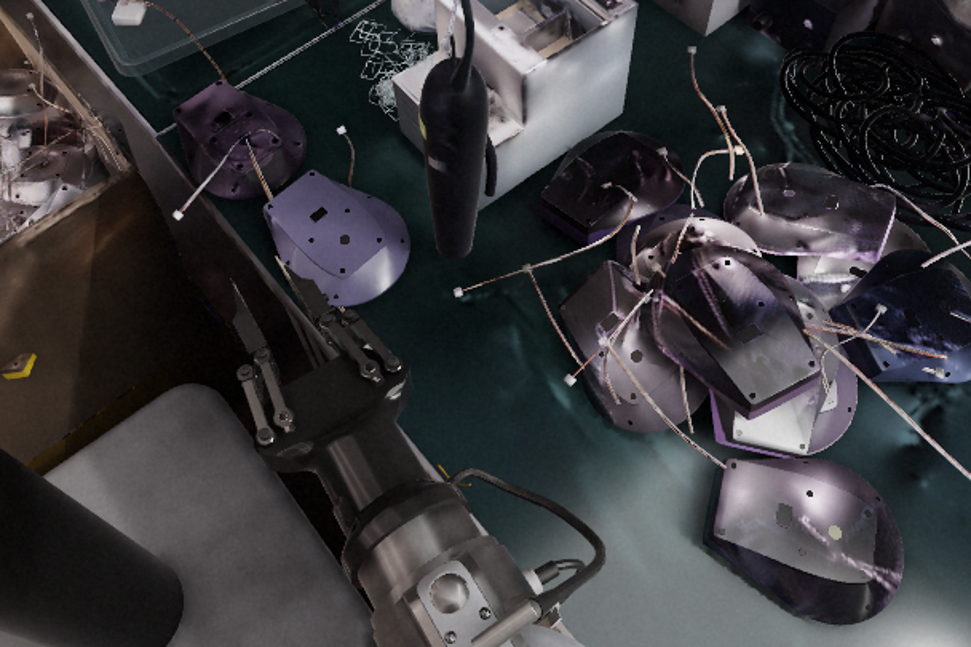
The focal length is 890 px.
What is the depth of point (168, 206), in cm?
175.7
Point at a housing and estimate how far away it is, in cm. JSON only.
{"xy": [732, 305], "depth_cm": 66.0}
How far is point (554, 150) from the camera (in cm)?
84.1
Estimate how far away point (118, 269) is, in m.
1.105
